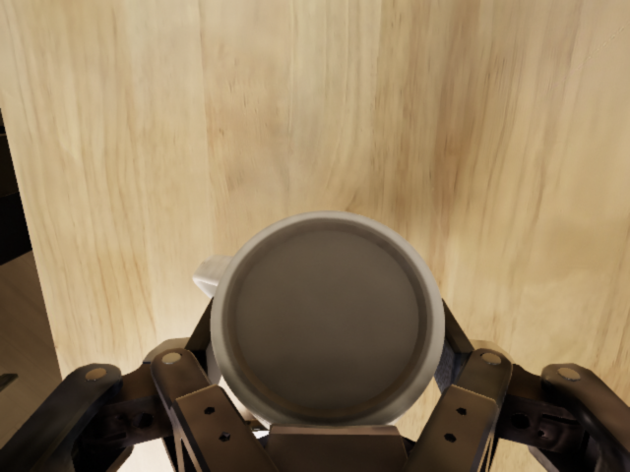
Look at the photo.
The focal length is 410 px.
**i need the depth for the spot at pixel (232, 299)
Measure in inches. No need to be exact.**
About 5 in.

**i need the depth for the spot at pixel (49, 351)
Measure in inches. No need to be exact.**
About 47 in.

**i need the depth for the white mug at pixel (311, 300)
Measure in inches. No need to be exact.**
About 5 in.

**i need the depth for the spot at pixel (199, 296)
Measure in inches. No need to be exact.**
About 11 in.

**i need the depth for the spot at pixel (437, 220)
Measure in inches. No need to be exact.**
About 10 in.

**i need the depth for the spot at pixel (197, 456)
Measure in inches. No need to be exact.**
About 3 in.

